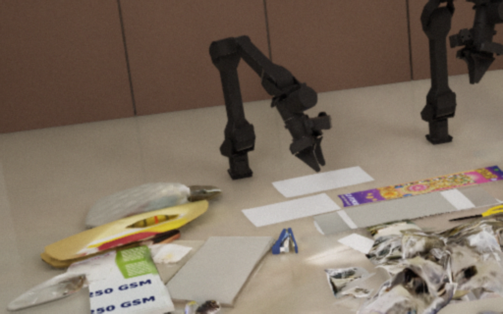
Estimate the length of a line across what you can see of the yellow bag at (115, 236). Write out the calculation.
Real size ≈ 44.4 cm
Opposite edges: (43, 260), (208, 206)
Size in the image = √((208 - 43)² + (260 - 206)²) = 174 px
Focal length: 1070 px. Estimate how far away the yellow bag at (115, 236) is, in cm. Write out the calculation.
Distance from the camera = focal length × real size / size in the image = 1070 × 44.4 / 174 = 273.0 cm
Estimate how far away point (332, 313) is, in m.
2.23
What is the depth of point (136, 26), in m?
3.70
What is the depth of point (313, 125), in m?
2.77
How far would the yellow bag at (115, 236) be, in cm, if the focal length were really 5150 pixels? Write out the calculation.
Distance from the camera = focal length × real size / size in the image = 5150 × 44.4 / 174 = 1314.1 cm
